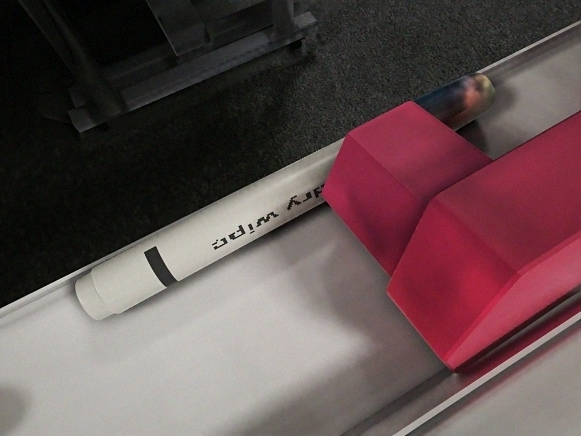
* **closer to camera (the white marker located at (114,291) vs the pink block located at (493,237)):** the pink block
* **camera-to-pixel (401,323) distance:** 110 mm
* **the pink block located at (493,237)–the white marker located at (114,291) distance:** 88 mm
